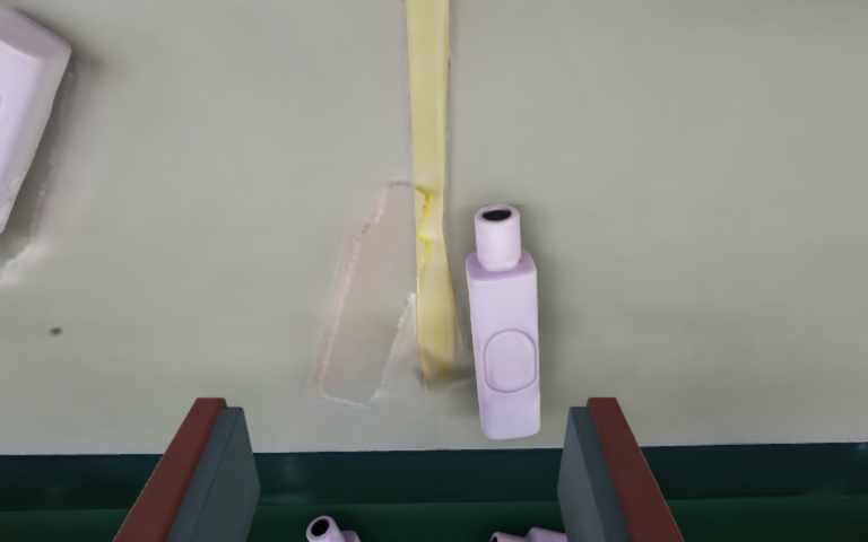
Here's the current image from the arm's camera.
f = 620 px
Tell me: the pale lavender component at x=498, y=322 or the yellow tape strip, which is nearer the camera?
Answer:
the pale lavender component
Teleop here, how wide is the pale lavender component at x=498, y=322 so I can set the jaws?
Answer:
about 1.4 cm
